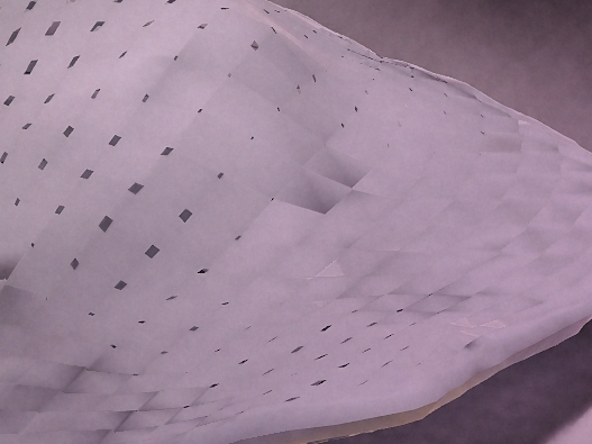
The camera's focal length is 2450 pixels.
**Question:** Depth to the point at column 395, row 358, please. In mm, please. Number only.
**Answer:** 484

**Question:** Need depth of the point at column 334, row 183 from the camera. In mm, please. Number only.
**Answer:** 541

**Question:** How far does the point at column 64, row 42 sit from the point at column 102, row 100? In mm, please. Number only.
**Answer:** 21

**Question:** Distance of the point at column 102, row 100 from the lens? In mm, please. Number only.
**Answer:** 531

**Question:** What's the as-the-crow-flies distance from the point at column 395, row 358 to the point at column 20, row 370? In mm, please. Number only.
**Answer:** 74

**Question:** So how far away from us is the point at column 20, row 370 in this picture? In mm, please. Number only.
**Answer:** 486

**Question:** Guess how far the point at column 206, row 333 is from the lens. In mm, please. Number only.
**Answer:** 506

